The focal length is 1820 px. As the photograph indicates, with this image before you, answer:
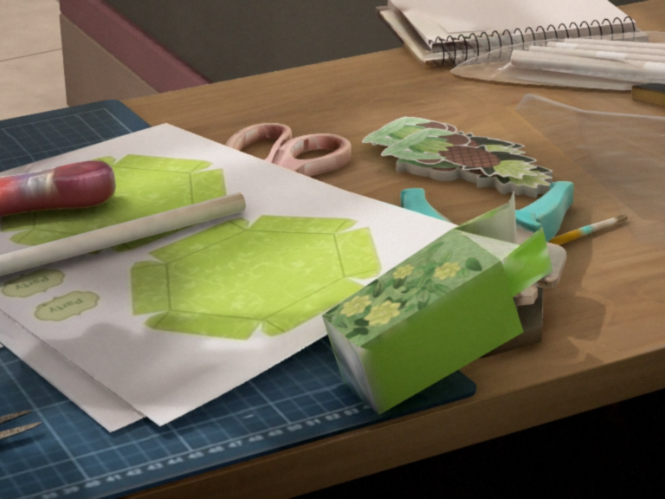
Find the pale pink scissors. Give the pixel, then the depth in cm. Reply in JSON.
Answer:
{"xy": [248, 136], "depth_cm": 116.5}

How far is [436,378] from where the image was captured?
0.860 metres

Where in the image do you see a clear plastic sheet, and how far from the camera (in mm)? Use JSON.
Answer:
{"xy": [602, 147], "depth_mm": 1151}

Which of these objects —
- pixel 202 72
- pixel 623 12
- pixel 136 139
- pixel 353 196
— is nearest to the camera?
pixel 353 196

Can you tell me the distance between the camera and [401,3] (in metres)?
1.375

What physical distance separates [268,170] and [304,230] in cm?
9.5

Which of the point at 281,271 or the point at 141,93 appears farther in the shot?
the point at 141,93

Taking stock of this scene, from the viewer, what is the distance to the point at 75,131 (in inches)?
46.72

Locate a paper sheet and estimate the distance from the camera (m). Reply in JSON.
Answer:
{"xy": [80, 390], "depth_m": 0.883}

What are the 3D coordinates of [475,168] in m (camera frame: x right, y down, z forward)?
(0.087, -0.049, 1.105)

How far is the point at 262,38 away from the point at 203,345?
60.51 inches

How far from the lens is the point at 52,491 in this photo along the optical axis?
808 millimetres

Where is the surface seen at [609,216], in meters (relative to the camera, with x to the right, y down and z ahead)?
(0.162, -0.019, 1.064)

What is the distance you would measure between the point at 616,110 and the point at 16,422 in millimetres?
518

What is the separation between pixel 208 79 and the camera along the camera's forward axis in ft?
8.716

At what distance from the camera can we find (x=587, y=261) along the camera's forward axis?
1012 millimetres

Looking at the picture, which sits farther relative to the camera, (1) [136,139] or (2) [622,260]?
(1) [136,139]

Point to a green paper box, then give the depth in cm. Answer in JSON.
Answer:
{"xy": [395, 363], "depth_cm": 84.1}

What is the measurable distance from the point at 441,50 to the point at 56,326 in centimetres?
45.8

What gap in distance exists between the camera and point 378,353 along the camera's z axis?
2.732 ft

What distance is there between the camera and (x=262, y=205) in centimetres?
103.9
